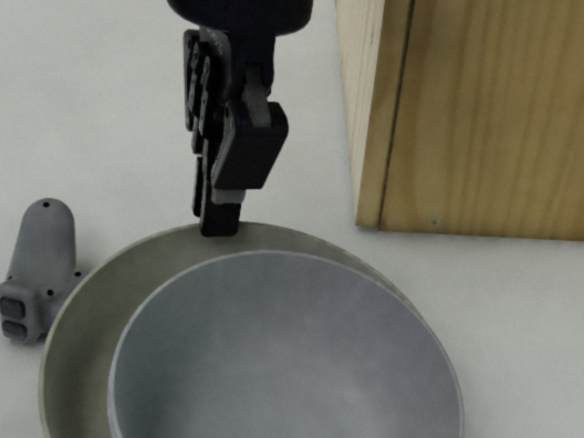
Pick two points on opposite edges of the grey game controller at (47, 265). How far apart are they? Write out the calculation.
Physical span: about 9.6 cm
Edge pixels: (21, 341), (68, 207)
Span in pixels = sqrt((68 - 21)^2 + (341 - 207)^2) = 142 px
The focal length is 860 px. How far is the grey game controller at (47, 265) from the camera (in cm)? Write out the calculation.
Depth = focal length * physical span / span in pixels = 860 * 9.6 / 142 = 58.1 cm
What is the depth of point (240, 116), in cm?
41.1
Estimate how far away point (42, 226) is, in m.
0.562
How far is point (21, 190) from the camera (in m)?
0.665
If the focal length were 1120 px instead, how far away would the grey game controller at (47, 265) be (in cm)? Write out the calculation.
Depth = focal length * physical span / span in pixels = 1120 * 9.6 / 142 = 75.7 cm
